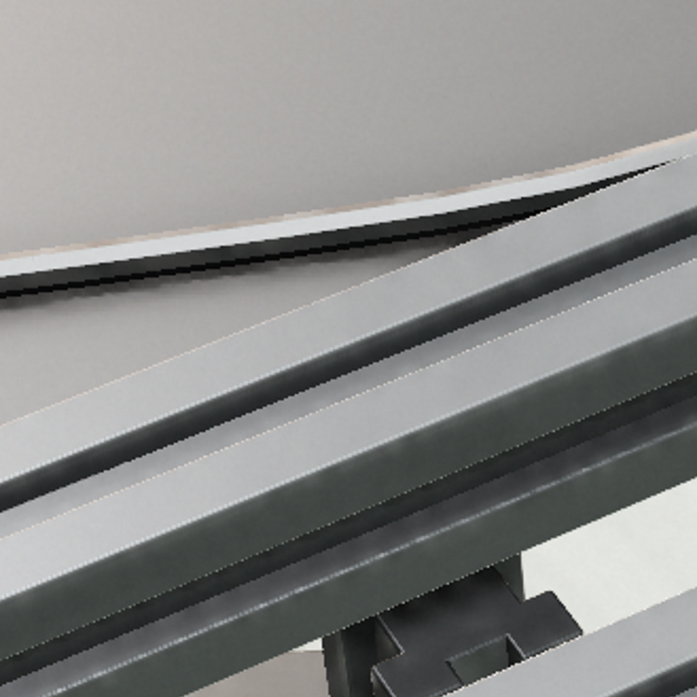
Operator: In terms of distance to the camera, which is greater: point <640, 399> or point <348, 13>?
Robot: point <348, 13>
Operator: Please give distance of point <556, 221> from point <640, 399>. Answer in metres. Leave out the unit.
Robot: 0.027
Operator: How far off is point <674, 435> from whoever took this picture in metres? Leave out the unit.
Robot: 0.452
Operator: What's the range from the camera to point <172, 354> in metres? Leave out the unit.
Robot: 0.481
Operator: Distance from point <505, 170> to point <348, 13> in metres? Leave out the unit.
Robot: 0.049
Operator: Point <505, 170> vs point <547, 560>, which is nearer the lens?
Robot: point <505, 170>
